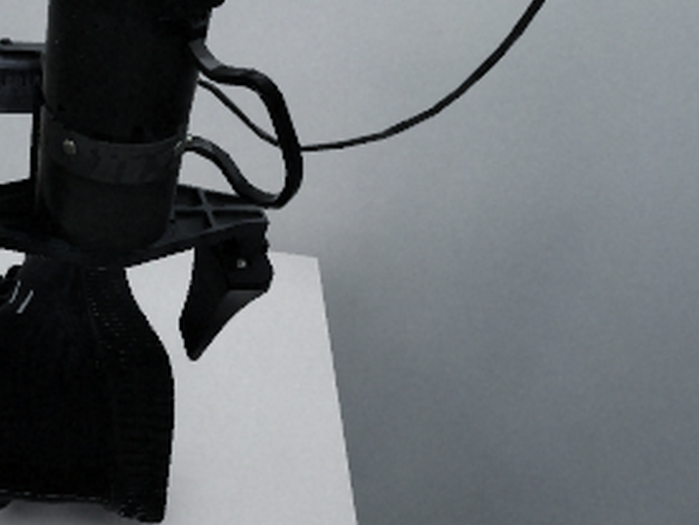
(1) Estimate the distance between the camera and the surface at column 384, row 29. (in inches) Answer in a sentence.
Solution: Its depth is about 28.8 inches.
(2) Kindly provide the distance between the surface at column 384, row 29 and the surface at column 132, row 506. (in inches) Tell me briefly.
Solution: Around 19.5 inches.
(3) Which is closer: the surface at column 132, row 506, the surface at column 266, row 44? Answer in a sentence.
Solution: It's the surface at column 132, row 506.
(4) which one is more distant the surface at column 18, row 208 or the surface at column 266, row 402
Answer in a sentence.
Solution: The surface at column 266, row 402 lies farther out.
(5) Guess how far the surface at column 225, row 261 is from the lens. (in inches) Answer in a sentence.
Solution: The camera is 14.6 inches from the surface at column 225, row 261.
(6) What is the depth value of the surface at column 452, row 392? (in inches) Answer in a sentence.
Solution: The camera is 33.8 inches from the surface at column 452, row 392.
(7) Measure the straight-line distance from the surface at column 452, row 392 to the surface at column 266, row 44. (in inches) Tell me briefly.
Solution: ~15.1 inches
